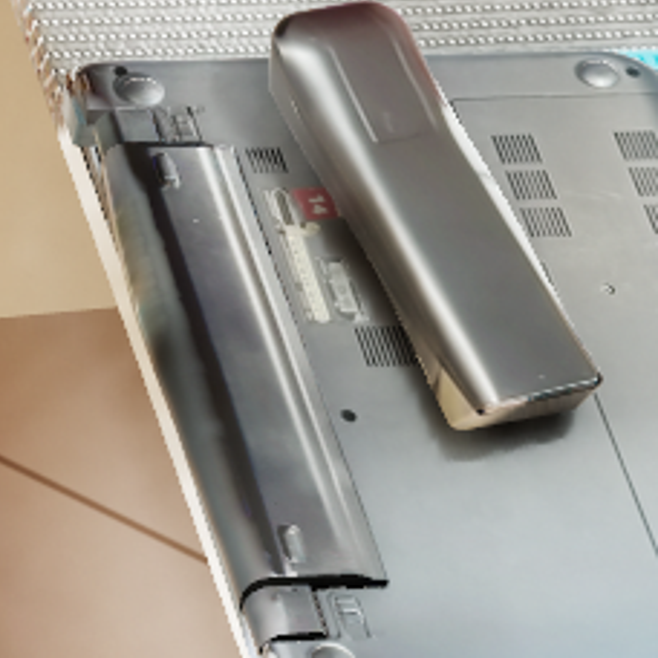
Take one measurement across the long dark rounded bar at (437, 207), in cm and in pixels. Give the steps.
Real span ≈ 5.5 cm
Edges: (364, 249), (492, 177)
Span in pixels = √((492 − 364)² + (249 − 177)²) = 147 px
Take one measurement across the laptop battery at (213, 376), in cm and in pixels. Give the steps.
Real span ≈ 5.7 cm
Edges: (161, 396), (302, 344)
Span in pixels = √((302 − 161)² + (396 − 344)²) = 150 px
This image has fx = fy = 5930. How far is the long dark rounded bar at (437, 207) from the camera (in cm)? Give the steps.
Distance from the camera = focal length × real span / span in pixels = 5930 × 5.5 / 147 = 221.9 cm
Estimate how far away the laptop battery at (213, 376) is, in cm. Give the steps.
Distance from the camera = focal length × real span / span in pixels = 5930 × 5.7 / 150 = 225.3 cm
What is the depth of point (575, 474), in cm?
211.3
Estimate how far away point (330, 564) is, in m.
2.052
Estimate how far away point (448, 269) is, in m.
2.153
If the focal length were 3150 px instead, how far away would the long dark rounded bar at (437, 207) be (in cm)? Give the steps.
Distance from the camera = focal length × real span / span in pixels = 3150 × 5.5 / 147 = 117.9 cm
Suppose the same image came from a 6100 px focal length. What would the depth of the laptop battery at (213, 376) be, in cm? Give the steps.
Distance from the camera = focal length × real span / span in pixels = 6100 × 5.7 / 150 = 231.8 cm
